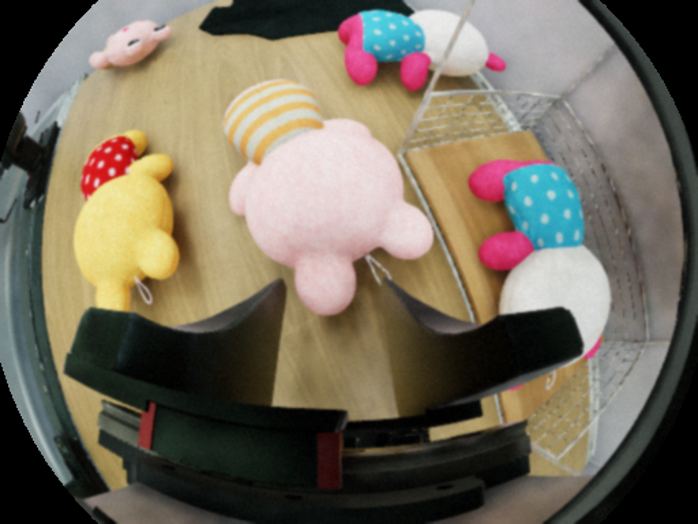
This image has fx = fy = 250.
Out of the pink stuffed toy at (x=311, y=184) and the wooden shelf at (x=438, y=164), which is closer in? The pink stuffed toy
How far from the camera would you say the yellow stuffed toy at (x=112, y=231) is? About 0.120 m
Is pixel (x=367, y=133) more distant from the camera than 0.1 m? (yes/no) Yes
